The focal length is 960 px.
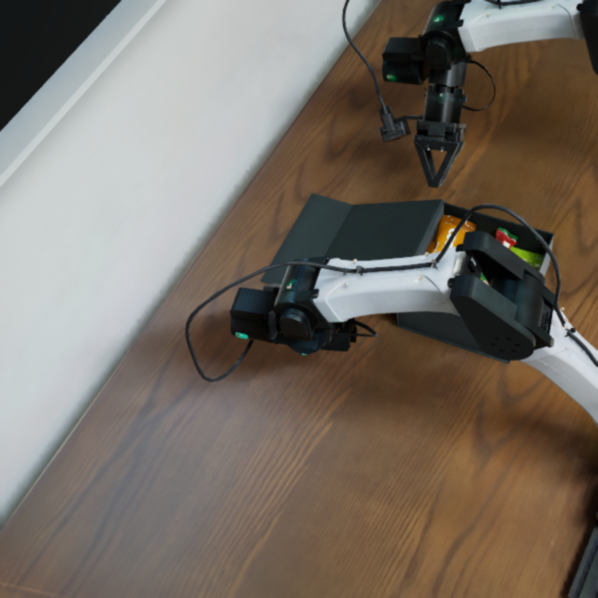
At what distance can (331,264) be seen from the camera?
3.717ft

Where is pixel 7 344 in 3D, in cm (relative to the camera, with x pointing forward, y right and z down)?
(135.3, -41.0, 6.4)

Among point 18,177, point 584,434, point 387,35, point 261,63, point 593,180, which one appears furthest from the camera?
point 387,35

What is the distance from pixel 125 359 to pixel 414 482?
0.495 m

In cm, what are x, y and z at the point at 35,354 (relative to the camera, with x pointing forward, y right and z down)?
(141.9, -39.0, 8.2)

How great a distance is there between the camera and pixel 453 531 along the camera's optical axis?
130.0 cm

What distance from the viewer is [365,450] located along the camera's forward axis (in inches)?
54.38

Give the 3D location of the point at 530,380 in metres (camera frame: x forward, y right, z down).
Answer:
(1.416, 0.341, 0.121)

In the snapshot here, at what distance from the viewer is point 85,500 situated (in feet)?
4.548

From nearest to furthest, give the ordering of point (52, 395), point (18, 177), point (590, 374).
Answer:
point (590, 374) → point (18, 177) → point (52, 395)

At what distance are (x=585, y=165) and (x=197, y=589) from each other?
3.091 ft

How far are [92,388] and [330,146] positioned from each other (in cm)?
59.6

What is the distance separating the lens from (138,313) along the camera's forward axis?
164.7 centimetres

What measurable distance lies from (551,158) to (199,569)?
90.4cm

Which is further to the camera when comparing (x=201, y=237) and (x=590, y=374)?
(x=201, y=237)

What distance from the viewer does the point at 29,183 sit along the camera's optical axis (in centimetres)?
127.3

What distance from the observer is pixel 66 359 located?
4.918 ft

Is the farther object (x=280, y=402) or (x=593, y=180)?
(x=593, y=180)

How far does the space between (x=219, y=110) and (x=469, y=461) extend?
731mm

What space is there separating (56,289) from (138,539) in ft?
1.249

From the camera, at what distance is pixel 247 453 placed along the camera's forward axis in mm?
1400

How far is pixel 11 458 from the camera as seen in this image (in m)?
1.460

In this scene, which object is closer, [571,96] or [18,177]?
[18,177]
